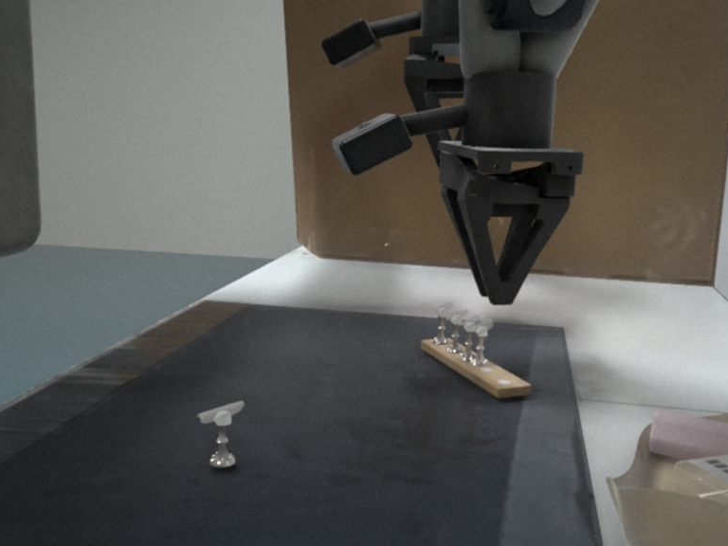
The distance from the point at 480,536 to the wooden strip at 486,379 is 182 mm.
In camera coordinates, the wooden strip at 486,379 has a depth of 512 mm.
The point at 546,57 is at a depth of 484 mm.
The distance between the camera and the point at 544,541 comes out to 335 mm.
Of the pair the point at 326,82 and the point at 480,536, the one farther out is the point at 326,82.
